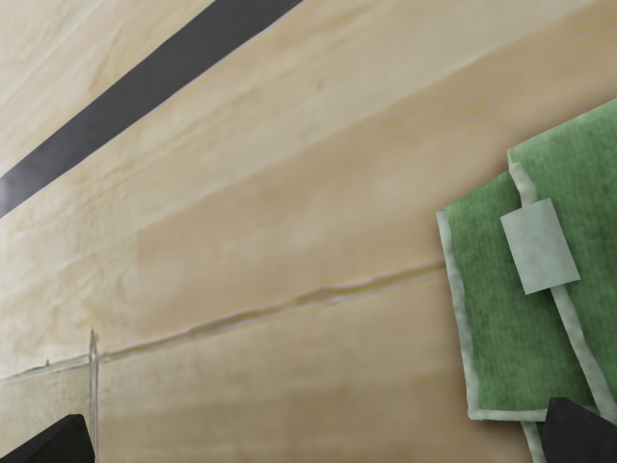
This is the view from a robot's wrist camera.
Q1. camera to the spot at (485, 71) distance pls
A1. 16.2 cm.

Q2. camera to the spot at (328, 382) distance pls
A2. 18.2 cm.

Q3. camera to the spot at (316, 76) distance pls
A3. 20.8 cm.

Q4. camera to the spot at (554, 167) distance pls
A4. 13.5 cm.

